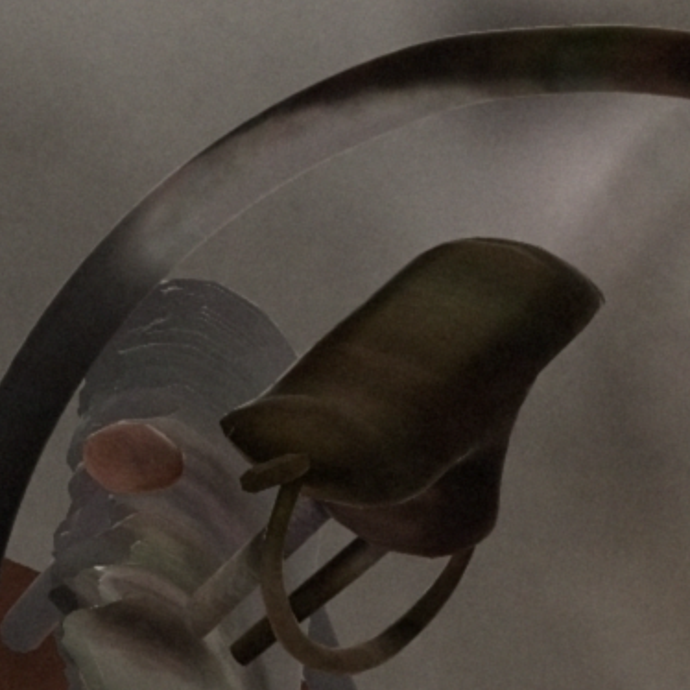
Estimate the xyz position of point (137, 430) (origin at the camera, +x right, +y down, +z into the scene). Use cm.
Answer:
(-6.8, 2.8, 87.7)

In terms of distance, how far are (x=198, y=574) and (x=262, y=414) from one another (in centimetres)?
19.3

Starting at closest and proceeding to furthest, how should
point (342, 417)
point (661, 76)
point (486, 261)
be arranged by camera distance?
point (342, 417), point (486, 261), point (661, 76)

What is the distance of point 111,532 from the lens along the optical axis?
110.2 centimetres

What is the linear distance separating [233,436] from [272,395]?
31 mm

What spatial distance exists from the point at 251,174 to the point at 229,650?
0.668 ft

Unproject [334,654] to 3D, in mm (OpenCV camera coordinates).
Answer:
(-4, 120, 1048)

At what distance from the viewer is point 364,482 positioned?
96.8 cm

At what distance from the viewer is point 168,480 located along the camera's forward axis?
2.945ft

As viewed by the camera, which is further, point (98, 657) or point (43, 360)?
point (43, 360)

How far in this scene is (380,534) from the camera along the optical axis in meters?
1.047

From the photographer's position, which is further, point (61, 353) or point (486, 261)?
point (61, 353)

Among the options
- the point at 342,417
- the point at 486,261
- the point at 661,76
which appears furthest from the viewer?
the point at 661,76

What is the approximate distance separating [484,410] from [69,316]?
224 mm

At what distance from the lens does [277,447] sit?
0.938 m

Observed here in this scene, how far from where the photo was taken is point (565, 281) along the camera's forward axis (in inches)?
42.04

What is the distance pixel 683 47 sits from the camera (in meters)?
1.140

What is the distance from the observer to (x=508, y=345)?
103.8cm

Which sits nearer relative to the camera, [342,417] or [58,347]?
[342,417]

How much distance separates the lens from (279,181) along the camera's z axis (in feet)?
3.820

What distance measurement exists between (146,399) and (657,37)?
0.879 feet

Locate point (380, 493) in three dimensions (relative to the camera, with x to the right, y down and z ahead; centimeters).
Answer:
(1.3, 5.4, 98.1)

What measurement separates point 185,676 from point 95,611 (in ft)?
0.167
